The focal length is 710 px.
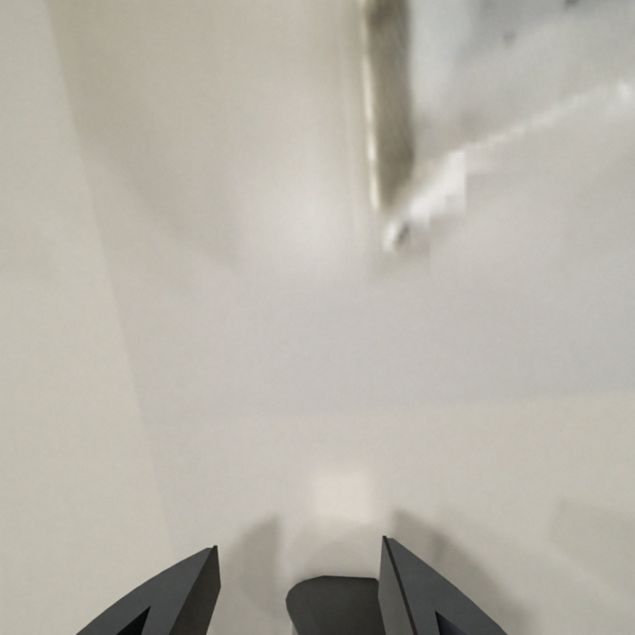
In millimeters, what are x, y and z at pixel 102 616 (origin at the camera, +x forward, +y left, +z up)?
(108, 32, -45)

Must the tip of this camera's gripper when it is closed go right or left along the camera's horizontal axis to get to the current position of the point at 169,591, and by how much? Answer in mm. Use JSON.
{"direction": "left", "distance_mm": 20}

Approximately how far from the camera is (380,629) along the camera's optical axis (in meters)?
0.18

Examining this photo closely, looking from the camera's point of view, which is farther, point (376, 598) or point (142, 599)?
point (376, 598)

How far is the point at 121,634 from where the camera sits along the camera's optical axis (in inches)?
4.14

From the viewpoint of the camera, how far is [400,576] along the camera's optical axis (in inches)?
4.48

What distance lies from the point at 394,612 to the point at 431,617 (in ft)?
0.04

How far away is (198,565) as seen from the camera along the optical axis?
0.391ft

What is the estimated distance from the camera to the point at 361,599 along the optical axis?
0.19m

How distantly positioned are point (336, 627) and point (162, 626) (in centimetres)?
8.4

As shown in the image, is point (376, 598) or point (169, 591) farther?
point (376, 598)

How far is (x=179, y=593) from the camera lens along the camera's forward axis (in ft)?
0.37

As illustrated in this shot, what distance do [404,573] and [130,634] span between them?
0.04 m

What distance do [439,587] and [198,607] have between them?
1.54 inches

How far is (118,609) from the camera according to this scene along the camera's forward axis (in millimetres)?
109

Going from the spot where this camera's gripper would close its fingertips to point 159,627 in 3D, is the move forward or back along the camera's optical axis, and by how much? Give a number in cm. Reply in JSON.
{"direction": "back", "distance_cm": 2.1}

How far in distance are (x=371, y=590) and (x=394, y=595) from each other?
0.263ft

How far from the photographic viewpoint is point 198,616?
117mm

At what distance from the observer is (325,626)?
0.18m

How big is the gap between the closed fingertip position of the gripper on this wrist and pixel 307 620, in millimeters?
63

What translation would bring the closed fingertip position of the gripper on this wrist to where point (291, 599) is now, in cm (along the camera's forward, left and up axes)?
(6.0, 0.3, -3.0)

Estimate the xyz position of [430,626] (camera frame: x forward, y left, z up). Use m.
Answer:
(0.104, -0.017, -0.045)

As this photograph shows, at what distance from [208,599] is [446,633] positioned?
0.04 metres

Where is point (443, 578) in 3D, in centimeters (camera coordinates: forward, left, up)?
(11.3, -2.0, -4.2)
